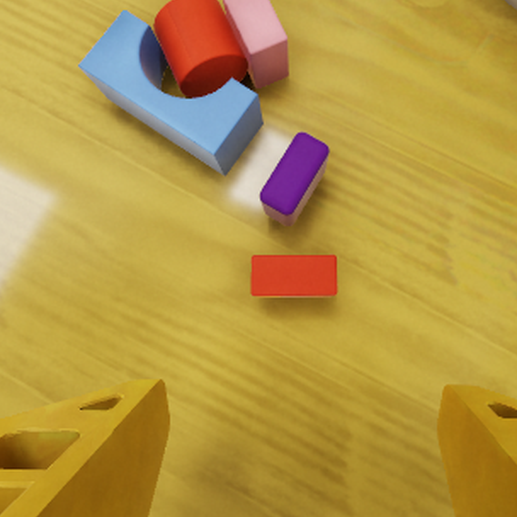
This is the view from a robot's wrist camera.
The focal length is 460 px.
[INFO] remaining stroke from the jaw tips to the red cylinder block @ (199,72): 114 millimeters.
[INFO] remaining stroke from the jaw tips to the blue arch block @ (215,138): 93 millimeters.
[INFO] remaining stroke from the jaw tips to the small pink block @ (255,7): 123 millimeters.
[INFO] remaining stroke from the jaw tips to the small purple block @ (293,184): 83 millimeters.
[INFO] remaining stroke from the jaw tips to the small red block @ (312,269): 67 millimeters.
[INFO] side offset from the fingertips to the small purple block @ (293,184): Left 4 millimeters.
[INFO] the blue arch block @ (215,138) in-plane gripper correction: Left 31 millimeters, up 28 millimeters.
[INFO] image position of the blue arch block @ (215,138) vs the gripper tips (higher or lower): Higher.
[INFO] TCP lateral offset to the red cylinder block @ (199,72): Left 39 millimeters.
